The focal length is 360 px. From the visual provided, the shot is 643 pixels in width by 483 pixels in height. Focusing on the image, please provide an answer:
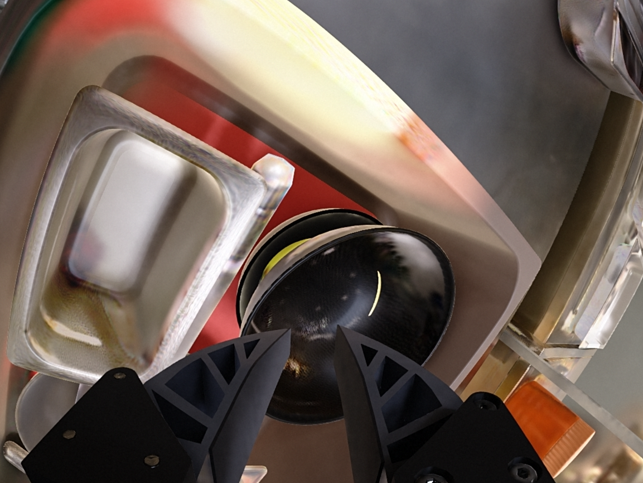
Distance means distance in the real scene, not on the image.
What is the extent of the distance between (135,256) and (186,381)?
8.58 inches

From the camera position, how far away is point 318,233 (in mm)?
317

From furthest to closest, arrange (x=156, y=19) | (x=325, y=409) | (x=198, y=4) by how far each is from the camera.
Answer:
(x=325, y=409)
(x=156, y=19)
(x=198, y=4)

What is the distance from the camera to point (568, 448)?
1.768 feet

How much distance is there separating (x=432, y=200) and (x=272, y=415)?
18.9 centimetres

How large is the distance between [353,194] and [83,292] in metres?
0.253

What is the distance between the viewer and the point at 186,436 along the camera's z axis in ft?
0.210

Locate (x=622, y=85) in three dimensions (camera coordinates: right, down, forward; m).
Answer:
(0.480, -0.247, 0.388)

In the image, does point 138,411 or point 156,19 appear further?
point 156,19

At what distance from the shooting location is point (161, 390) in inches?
2.66

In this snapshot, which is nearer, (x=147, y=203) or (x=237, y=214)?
(x=237, y=214)

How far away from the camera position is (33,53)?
87mm

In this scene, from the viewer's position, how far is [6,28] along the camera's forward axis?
6.9 centimetres

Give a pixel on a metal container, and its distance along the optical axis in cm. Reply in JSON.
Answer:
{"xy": [122, 258], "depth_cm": 25.7}

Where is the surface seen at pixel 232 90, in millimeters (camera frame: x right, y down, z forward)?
(-58, -100, 216)

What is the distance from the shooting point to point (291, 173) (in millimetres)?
212

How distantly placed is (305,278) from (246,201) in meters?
0.109

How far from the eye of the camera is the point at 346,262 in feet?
0.942
